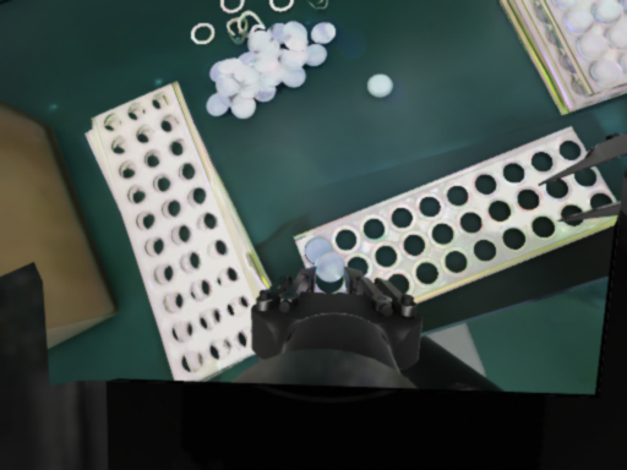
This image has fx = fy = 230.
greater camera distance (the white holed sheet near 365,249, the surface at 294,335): the white holed sheet near 365,249
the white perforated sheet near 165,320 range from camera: 264 millimeters
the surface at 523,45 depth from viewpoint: 291 millimeters
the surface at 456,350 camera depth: 804 millimeters
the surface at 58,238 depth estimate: 248 millimeters
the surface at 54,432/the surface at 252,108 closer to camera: the surface at 54,432
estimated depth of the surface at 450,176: 270 millimeters
